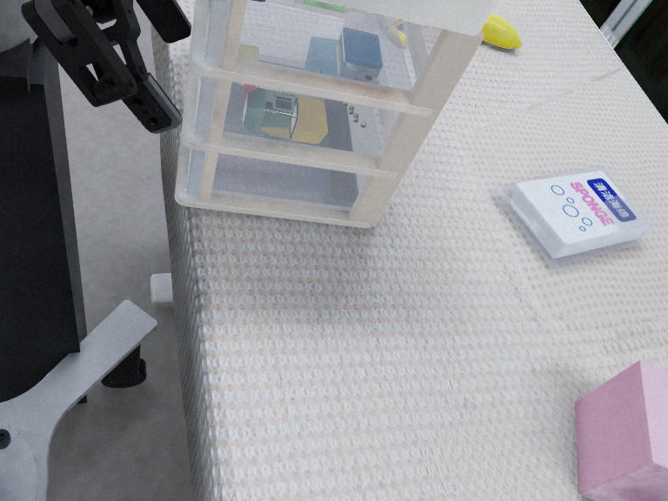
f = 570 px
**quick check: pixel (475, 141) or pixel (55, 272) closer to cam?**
pixel (475, 141)

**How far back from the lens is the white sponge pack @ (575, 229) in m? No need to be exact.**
0.52 meters

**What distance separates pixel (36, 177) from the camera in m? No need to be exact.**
0.55 meters

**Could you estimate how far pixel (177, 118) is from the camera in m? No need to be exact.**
0.35 meters

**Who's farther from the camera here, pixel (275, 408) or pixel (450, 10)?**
pixel (275, 408)

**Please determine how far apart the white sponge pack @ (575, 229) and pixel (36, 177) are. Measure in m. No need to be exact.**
0.51 meters

